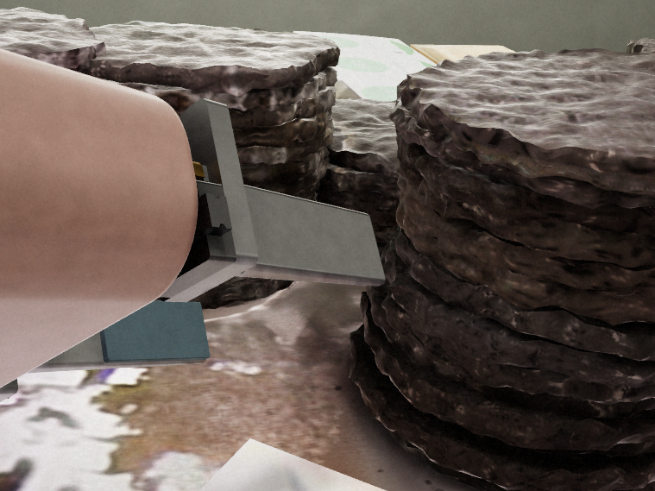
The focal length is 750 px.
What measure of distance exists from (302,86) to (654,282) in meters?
0.270

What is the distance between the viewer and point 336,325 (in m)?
0.497

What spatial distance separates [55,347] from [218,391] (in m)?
0.264

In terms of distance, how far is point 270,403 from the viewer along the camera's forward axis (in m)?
0.414

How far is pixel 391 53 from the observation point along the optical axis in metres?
1.147

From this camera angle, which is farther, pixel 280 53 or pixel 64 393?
pixel 280 53

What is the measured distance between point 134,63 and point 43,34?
81 mm

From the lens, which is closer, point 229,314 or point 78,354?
point 78,354

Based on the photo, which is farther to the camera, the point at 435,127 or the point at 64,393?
the point at 64,393

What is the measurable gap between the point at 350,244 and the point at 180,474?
0.650ft

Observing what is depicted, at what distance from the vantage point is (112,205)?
0.418ft

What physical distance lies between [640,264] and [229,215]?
0.689 ft

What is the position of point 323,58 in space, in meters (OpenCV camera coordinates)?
(-0.003, -0.133, 0.536)

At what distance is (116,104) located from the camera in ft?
0.443

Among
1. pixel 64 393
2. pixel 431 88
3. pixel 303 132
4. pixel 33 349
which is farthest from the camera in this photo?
pixel 303 132

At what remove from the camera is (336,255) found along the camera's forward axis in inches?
8.11

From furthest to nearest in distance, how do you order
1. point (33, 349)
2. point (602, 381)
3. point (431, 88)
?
point (431, 88), point (602, 381), point (33, 349)

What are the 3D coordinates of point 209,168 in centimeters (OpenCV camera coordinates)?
(-2.5, -1.6, 15.5)

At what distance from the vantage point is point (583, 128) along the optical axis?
0.298m

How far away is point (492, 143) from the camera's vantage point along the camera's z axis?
29.6 cm

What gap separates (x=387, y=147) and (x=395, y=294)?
208 mm

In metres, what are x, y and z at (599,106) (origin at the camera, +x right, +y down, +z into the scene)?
(0.116, -0.059, 0.327)

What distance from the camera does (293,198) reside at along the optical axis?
20.1cm
